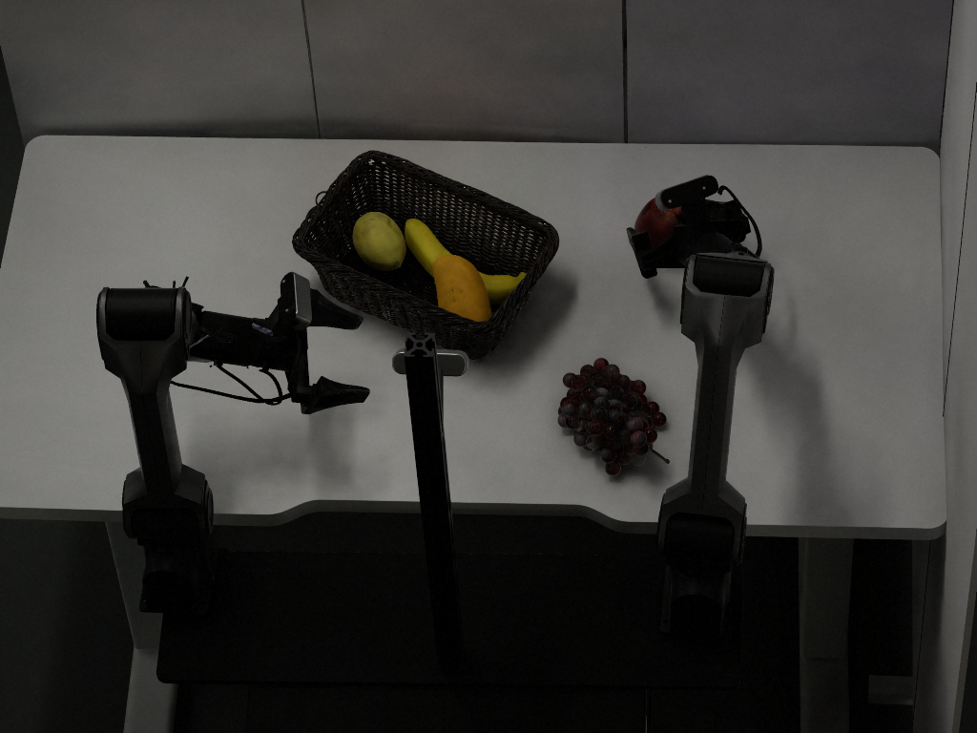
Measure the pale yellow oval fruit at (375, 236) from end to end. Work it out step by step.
True size ≈ 8.1 cm
Edge pixels: (361, 215), (396, 268)
Size in pixels = sqrt((396 - 361)^2 + (268 - 215)^2) = 64 px
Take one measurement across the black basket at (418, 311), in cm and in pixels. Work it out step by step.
True size ≈ 19.5 cm
Edge pixels: (389, 323), (453, 180)
Size in pixels = sqrt((453 - 389)^2 + (323 - 180)^2) = 157 px
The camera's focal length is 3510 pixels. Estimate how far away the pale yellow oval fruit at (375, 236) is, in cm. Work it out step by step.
Distance from the camera = focal length * true size / size in pixels = 3510 * 8.1 / 64 = 444.2 cm
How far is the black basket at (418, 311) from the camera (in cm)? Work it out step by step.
Distance from the camera = focal length * true size / size in pixels = 3510 * 19.5 / 157 = 436.0 cm
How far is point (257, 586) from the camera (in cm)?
407.7
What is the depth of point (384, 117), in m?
4.50
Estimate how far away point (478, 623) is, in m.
4.03
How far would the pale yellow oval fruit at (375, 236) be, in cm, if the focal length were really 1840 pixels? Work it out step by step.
Distance from the camera = focal length * true size / size in pixels = 1840 * 8.1 / 64 = 232.9 cm
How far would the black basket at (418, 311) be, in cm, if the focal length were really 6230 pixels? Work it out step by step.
Distance from the camera = focal length * true size / size in pixels = 6230 * 19.5 / 157 = 773.8 cm
